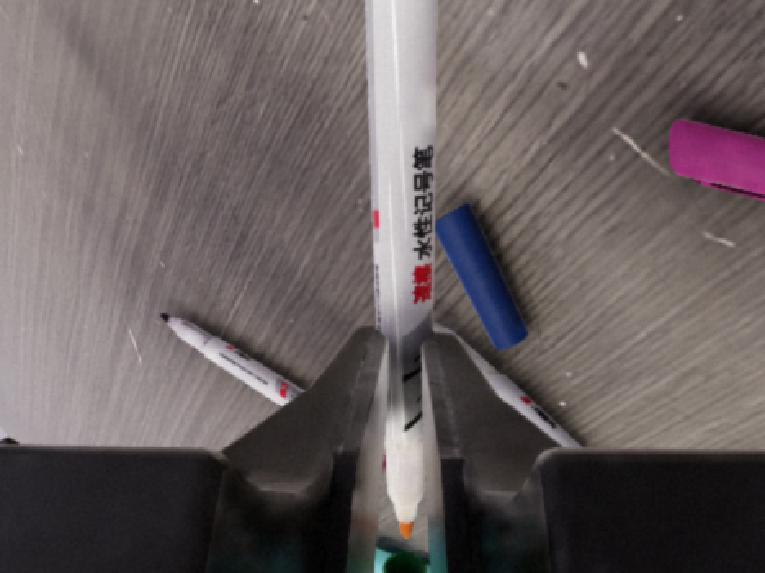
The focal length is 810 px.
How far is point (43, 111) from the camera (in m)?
0.345
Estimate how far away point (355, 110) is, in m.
0.223
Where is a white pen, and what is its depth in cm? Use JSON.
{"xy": [409, 186], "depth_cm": 12.1}
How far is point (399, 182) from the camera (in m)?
0.120
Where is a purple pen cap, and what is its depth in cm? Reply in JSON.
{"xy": [744, 162], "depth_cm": 14.7}
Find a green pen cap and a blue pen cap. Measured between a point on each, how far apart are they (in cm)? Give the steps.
Green pen cap: at (406, 565), depth ≈ 20.3 cm
Blue pen cap: at (471, 247), depth ≈ 21.2 cm
Offset across the image ≈ 8.5 cm
Depth offset = 21.2 - 20.3 = 0.9 cm
Straight-line distance = √(offset across the image² + depth offset²) = √(8.5² + 0.9²) = 8.5 cm
